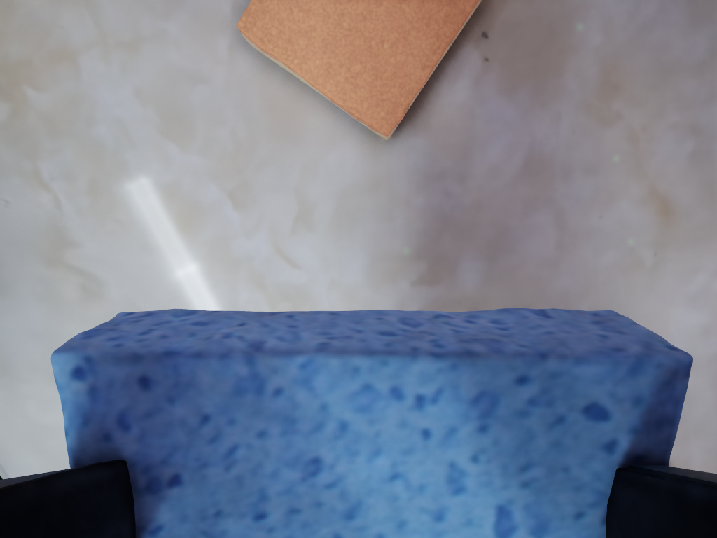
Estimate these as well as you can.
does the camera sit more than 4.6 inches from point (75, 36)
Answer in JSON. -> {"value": true}
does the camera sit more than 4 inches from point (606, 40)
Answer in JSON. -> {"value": true}
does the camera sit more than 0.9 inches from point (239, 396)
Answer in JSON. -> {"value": true}
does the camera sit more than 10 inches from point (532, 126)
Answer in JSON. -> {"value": false}
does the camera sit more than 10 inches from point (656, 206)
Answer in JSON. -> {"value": false}
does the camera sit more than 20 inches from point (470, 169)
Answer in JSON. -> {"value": false}
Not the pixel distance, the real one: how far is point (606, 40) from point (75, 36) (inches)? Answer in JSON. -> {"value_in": 8.4}
